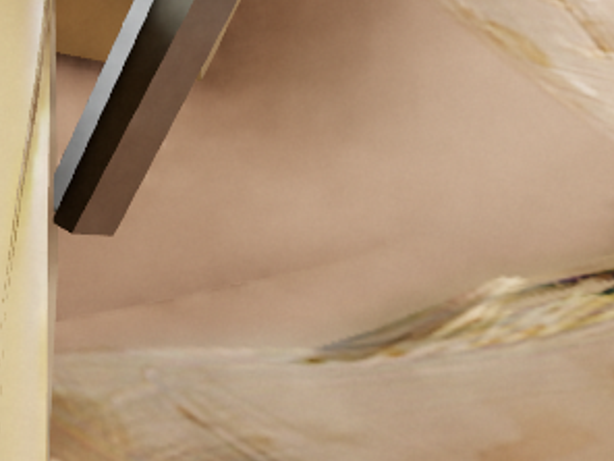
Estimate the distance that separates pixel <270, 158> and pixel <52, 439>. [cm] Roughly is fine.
10
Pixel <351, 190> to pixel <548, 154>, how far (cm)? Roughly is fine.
4
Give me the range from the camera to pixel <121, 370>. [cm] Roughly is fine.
45
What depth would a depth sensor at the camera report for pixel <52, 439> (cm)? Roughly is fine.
43
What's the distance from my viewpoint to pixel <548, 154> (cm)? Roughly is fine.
53
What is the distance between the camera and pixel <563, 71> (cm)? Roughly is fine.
56
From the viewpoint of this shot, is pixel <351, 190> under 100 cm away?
Yes.
